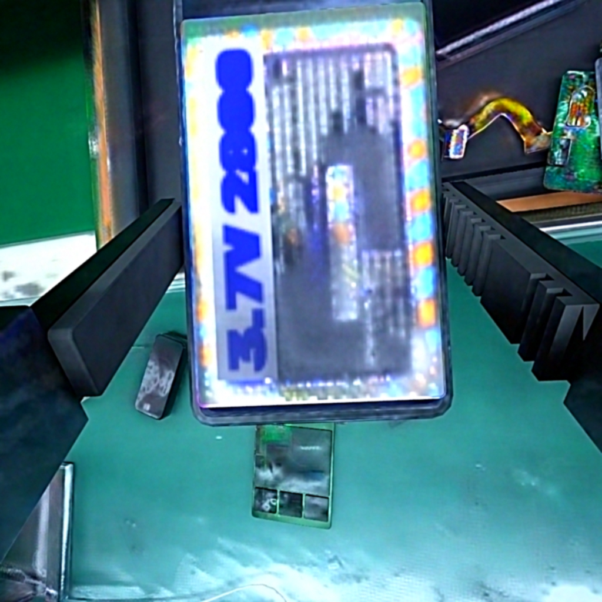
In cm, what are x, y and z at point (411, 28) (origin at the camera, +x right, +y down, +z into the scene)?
(2.4, -5.9, 8.2)

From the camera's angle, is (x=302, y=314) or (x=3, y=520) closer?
(x=3, y=520)

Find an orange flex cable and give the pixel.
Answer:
(537, 142)

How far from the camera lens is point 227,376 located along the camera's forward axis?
83 mm

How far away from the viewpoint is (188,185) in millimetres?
84

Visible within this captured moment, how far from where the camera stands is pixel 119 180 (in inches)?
8.43

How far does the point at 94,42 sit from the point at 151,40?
0.220 feet

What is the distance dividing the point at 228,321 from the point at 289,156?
0.127ft

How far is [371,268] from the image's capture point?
8.2 centimetres

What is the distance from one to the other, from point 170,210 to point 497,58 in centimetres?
18.4

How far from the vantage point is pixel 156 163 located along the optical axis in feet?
0.721

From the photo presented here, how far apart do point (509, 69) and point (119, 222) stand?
0.215 m

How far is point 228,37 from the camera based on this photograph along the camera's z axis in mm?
84

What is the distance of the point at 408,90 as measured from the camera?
3.24 inches

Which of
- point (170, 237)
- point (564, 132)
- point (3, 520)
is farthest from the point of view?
point (564, 132)

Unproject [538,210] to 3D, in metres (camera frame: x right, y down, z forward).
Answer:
(0.120, -0.046, 0.191)

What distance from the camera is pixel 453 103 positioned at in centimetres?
18.6

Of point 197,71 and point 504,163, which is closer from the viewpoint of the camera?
point 197,71
